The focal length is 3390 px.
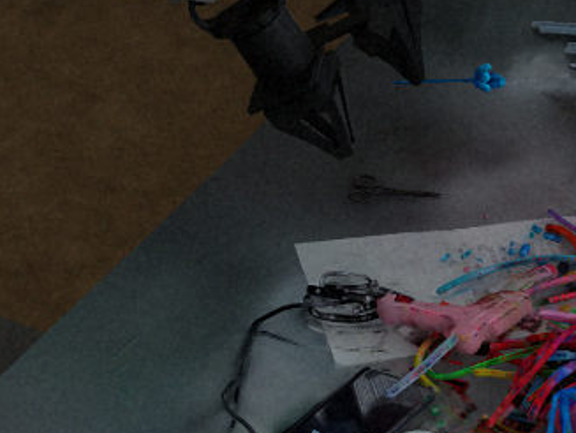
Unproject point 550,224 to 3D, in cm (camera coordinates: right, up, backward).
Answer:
(23.6, -0.7, -304.6)

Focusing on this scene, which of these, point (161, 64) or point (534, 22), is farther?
point (161, 64)

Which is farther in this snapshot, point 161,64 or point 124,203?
point 161,64

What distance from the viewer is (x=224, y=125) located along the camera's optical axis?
4.556 meters

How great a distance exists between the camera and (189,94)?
462.1 centimetres

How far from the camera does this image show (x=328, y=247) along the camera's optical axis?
3030mm

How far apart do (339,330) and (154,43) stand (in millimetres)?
1849

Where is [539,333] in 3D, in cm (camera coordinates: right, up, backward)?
(21.0, -9.8, -283.0)

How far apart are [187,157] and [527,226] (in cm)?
147.9

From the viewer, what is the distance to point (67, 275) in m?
4.266

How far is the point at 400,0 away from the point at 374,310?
0.356 metres

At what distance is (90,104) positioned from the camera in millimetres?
4597

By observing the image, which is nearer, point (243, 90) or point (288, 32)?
point (288, 32)

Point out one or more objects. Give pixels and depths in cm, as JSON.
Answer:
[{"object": "pink hot glue gun", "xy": [488, 312], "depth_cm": 288.6}]

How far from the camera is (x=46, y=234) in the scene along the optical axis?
434.0 cm

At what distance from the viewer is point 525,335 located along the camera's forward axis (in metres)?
2.924

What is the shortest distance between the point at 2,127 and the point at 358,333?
169.8 cm

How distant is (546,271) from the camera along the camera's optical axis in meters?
2.975
